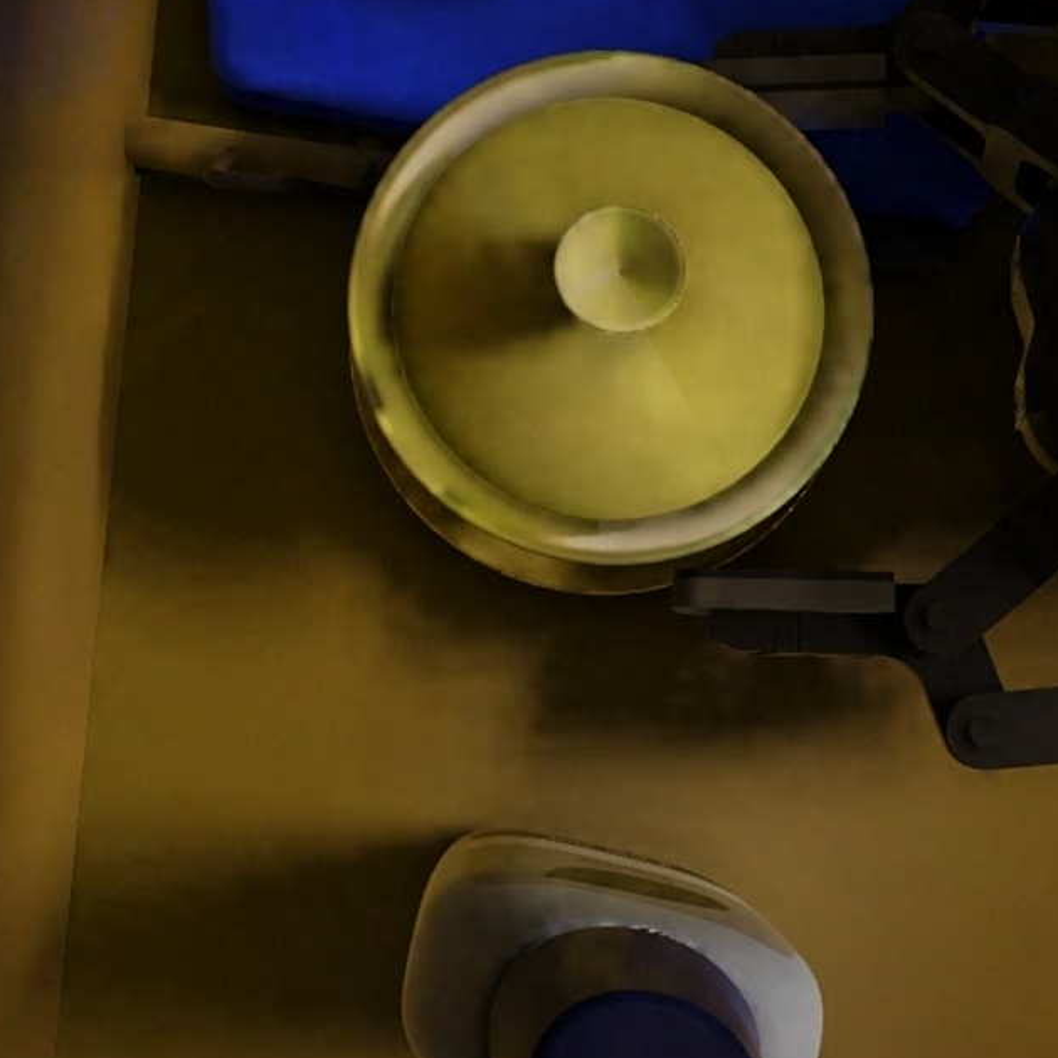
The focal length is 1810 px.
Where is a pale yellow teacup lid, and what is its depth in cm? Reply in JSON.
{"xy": [529, 345], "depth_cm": 29.9}
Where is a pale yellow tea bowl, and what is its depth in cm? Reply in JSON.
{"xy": [483, 505], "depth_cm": 30.4}
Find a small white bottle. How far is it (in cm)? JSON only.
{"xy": [520, 902], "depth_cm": 25.7}
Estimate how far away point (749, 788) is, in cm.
35.1
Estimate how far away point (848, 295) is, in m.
0.311
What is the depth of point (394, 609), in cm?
35.9
